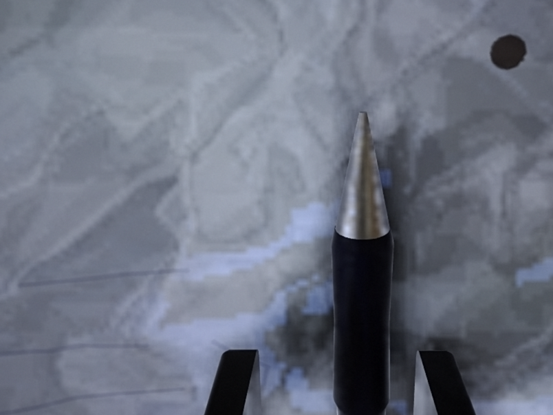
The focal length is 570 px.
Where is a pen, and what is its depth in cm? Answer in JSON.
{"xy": [353, 255], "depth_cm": 9.7}
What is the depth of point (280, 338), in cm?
11.9
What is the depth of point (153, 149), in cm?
9.8
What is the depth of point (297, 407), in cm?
12.8
